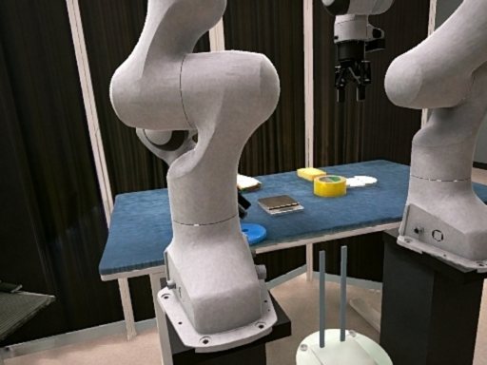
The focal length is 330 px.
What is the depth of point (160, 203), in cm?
114.0
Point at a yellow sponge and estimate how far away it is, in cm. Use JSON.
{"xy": [307, 174], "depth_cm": 130.1}
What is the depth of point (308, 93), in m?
1.677
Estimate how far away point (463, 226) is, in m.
0.610
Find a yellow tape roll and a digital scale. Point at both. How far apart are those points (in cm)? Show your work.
Yellow tape roll: pixel (333, 183), depth ≈ 108.4 cm
Digital scale: pixel (281, 202), depth ≈ 101.2 cm
Offset across the image ≈ 18.7 cm
Depth offset = 108.4 - 101.2 = 7.2 cm
Distance = √(offset across the image² + depth offset²) = √(18.7² + 7.2²) = 20.0 cm
